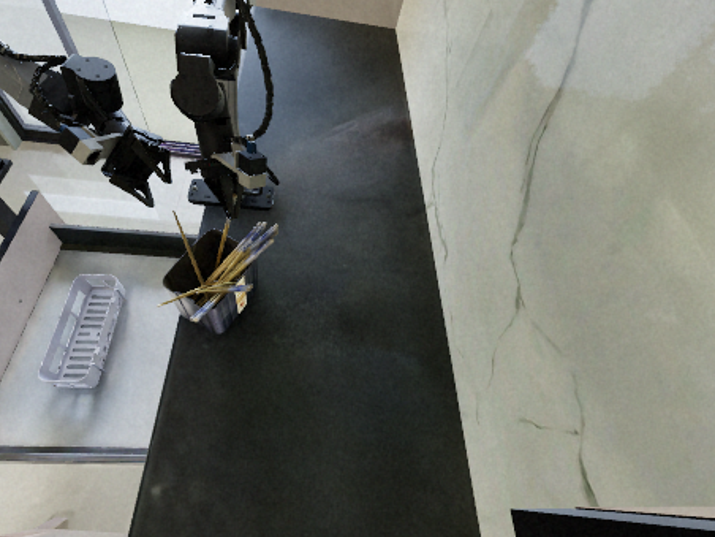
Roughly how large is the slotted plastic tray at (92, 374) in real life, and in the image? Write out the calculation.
Actual size ≈ 27.0 cm
Edges: (65, 387), (108, 275)
Apparent size = √((108 - 65)² + (387 - 275)²) = 120 px
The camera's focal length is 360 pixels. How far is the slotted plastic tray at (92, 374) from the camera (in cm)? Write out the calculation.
Depth = focal length · actual size / apparent size = 360 · 27.0 / 120 = 81.0 cm
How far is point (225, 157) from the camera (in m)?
0.531
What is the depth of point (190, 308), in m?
0.644
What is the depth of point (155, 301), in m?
0.926
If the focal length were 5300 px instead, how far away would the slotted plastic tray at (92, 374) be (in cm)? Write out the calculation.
Depth = focal length · actual size / apparent size = 5300 · 27.0 / 120 = 1192.5 cm
